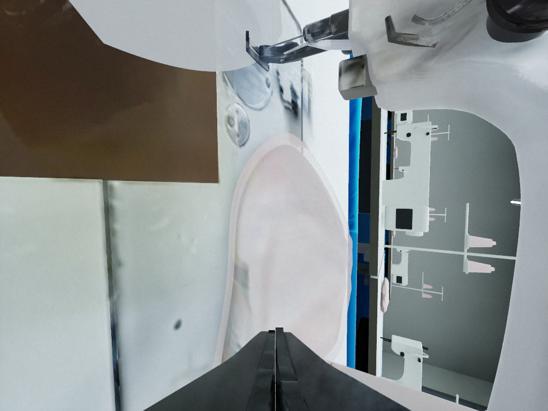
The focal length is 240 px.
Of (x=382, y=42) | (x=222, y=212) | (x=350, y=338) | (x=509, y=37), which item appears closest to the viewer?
(x=509, y=37)

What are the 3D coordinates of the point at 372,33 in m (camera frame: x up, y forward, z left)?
(0.077, 0.106, -0.044)

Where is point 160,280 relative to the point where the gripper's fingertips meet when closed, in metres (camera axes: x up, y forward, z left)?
(0.017, 0.018, 0.048)

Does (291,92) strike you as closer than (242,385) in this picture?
No

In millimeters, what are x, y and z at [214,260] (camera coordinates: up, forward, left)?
(-30, 128, 32)

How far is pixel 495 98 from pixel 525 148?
1.11 inches

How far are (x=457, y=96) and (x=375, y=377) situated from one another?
23.5cm

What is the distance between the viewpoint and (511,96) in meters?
0.09

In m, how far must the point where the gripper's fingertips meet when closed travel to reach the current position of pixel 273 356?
0.04

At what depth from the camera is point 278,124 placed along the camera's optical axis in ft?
0.62

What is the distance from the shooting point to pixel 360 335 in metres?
1.39

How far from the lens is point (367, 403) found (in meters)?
0.03

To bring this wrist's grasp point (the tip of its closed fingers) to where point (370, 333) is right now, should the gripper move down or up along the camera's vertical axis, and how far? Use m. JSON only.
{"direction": "down", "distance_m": 0.630}

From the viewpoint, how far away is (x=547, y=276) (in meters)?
0.09

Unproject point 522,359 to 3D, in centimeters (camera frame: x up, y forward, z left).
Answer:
(-6.5, 9.9, -10.5)

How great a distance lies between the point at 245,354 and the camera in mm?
53

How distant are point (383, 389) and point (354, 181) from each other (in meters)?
0.42

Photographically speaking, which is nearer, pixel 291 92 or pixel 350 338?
pixel 291 92

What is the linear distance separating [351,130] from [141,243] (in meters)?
0.54

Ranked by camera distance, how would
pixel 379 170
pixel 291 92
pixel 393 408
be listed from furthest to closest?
pixel 379 170, pixel 291 92, pixel 393 408

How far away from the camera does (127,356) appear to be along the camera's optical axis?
88mm

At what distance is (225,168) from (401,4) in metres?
0.11

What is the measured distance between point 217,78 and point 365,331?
1.61 m

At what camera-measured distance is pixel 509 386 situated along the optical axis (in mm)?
106

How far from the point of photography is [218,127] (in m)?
0.13

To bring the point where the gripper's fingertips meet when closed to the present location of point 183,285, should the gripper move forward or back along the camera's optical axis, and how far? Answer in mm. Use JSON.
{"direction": "forward", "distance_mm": 29}

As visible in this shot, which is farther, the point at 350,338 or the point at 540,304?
the point at 350,338
